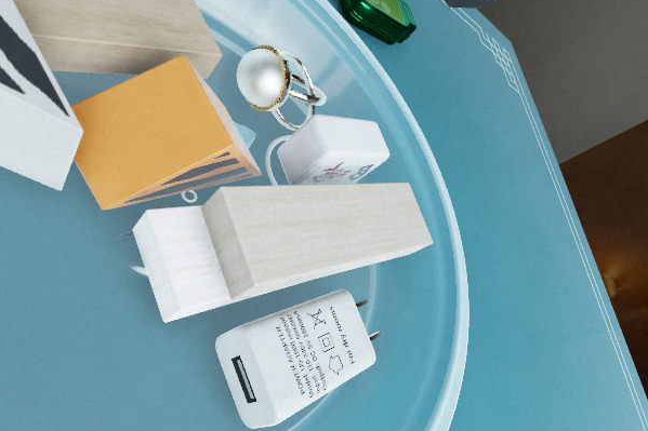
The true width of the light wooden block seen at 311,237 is 0.032 m.
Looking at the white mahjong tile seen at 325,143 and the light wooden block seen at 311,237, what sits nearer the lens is the light wooden block.
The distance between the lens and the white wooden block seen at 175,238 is 0.111 m.
